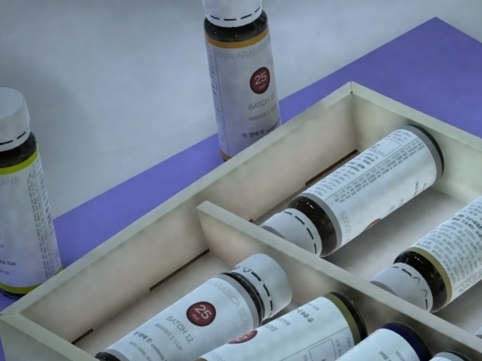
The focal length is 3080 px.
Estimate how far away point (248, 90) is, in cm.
114.0
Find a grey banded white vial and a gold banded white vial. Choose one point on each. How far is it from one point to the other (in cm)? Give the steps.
Grey banded white vial: at (409, 154), depth: about 112.3 cm
Gold banded white vial: at (444, 254), depth: about 107.1 cm
Offset in the image plane: about 3.8 cm
Depth offset = 112.3 - 107.1 = 5.2 cm
Distance = sqrt(offset in the image plane^2 + depth offset^2) = sqrt(3.8^2 + 5.2^2) = 6.4 cm
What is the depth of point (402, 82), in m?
1.202
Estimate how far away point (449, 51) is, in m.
1.215
